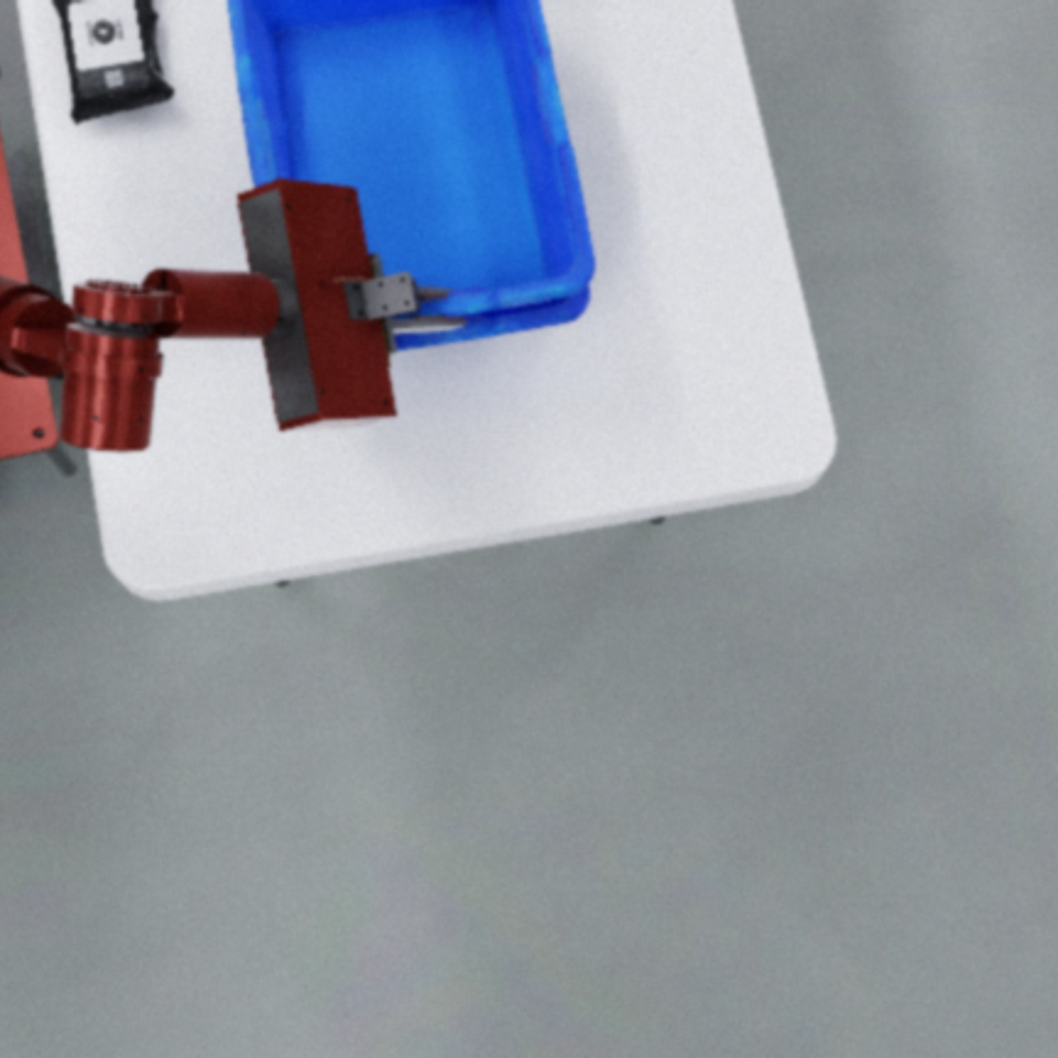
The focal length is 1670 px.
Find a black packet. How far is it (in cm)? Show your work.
Location: (113, 40)
Edges: (66, 62), (156, 46)
Apparent size = √((156 − 66)² + (62 − 46)²) = 91 px
Actual size ≈ 7.2 cm
Depth = focal length × actual size / apparent size = 1670 × 7.2 / 91 = 132.1 cm
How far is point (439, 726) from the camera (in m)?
2.06
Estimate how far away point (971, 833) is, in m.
2.09
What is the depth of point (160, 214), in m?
1.37
